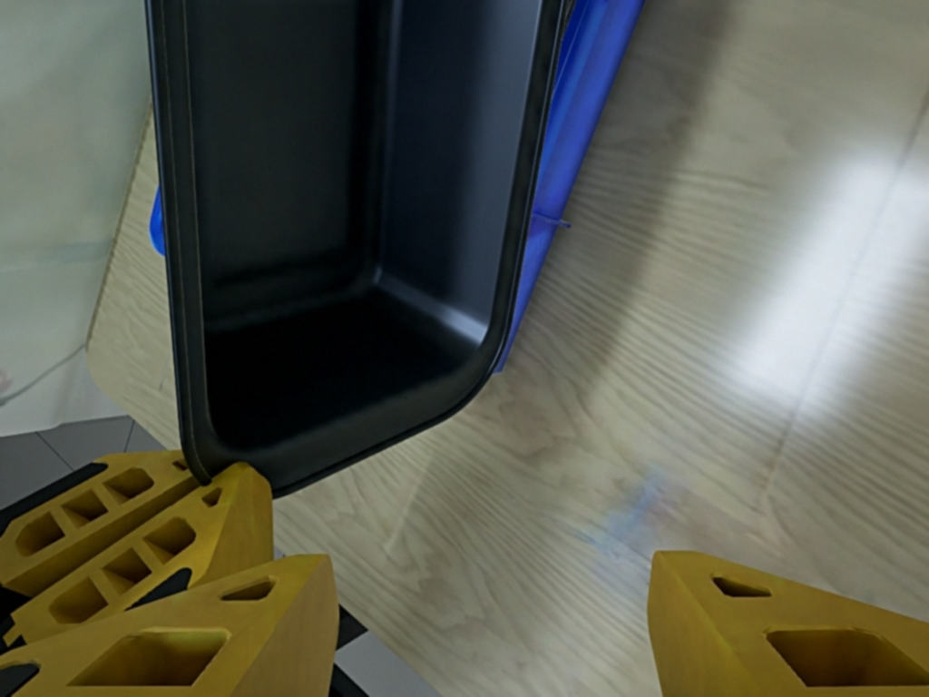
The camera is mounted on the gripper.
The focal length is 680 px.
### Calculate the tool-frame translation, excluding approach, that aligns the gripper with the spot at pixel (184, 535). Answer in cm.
Move 7.7cm left and 5.5cm down.

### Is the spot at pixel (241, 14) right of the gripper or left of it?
Left!

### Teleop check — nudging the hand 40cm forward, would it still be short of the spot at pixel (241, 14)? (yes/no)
No

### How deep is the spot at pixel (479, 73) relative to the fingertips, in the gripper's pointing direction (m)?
It's 0.172m.

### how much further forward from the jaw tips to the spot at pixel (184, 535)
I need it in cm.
Roughly 6.7cm ahead of the tips.

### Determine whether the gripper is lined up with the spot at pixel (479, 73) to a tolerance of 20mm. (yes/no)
No

